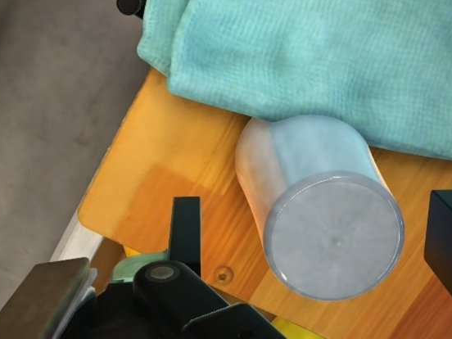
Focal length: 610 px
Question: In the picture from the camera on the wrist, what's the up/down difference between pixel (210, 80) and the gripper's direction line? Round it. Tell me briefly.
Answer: You need 3 cm up.

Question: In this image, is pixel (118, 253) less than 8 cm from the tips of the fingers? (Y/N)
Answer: N

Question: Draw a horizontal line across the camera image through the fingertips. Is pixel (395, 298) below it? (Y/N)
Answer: Y.

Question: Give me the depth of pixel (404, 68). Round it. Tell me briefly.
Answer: Close to 21 cm.

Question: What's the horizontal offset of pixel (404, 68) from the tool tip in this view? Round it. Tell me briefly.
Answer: That's 4 cm to the right.

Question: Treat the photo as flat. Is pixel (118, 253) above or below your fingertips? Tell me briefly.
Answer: Pixel (118, 253) appears below the fingertips in the photo.

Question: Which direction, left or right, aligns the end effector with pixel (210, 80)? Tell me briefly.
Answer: Easy: left.

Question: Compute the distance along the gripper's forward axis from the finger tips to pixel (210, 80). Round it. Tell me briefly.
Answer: Approximately 4 cm.

